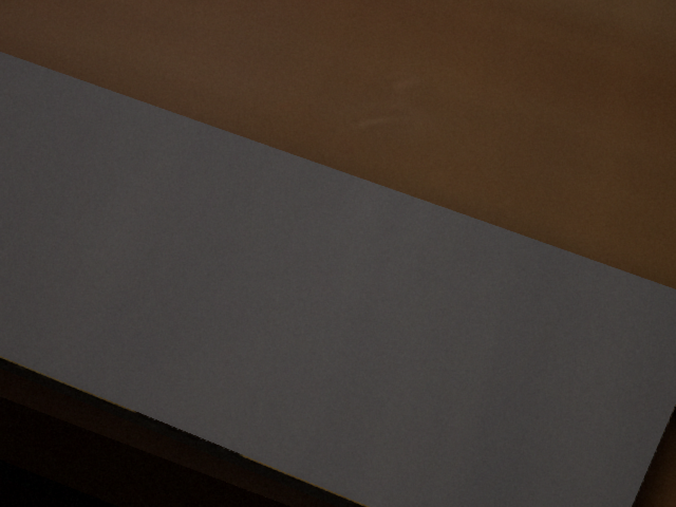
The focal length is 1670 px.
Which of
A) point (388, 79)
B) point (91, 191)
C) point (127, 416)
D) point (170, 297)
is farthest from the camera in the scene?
point (388, 79)

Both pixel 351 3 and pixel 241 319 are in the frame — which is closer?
pixel 241 319

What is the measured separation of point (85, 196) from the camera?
0.404 meters

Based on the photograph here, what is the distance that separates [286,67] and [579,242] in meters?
0.099

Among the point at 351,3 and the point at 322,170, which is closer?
the point at 322,170

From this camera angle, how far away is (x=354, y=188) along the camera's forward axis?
1.356ft

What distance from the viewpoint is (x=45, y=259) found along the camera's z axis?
38.7cm

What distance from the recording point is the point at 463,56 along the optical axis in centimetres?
46.7

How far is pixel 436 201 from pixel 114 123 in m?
0.084

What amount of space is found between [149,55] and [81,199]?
0.223 feet

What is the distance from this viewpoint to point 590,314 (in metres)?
0.386

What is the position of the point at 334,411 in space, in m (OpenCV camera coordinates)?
(-0.001, 0.034, 0.358)

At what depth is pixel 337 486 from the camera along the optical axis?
34.3 cm

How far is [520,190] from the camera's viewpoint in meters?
0.425

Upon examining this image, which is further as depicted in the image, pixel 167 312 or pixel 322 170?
pixel 322 170

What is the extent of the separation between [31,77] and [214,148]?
0.055 m

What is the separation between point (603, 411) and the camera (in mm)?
364

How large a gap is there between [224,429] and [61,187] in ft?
0.285

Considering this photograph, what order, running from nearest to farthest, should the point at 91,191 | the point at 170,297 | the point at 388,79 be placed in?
the point at 170,297, the point at 91,191, the point at 388,79

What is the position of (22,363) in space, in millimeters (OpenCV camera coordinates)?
(-68, 24, 362)

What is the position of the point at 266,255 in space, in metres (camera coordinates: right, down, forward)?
(-0.017, 0.000, 0.393)

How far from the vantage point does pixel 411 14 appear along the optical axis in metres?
0.480

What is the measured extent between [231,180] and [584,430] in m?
0.111
